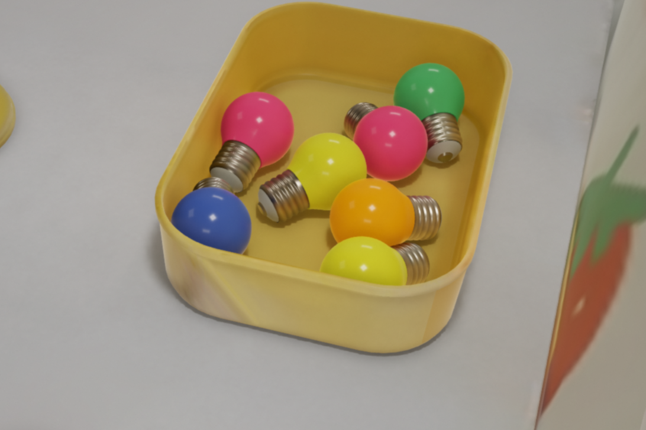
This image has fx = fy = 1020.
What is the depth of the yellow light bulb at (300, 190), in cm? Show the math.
Physical size ≈ 6.3 cm
Endpoints: (269, 218), (354, 142)
Size in the image = √((354 - 269)² + (218 - 142)²) = 114 px
Depth = focal length · physical size / size in the image = 1020 · 6.3 / 114 = 56.4 cm
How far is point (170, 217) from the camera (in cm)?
54.7
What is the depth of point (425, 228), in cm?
55.9
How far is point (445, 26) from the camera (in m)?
0.630
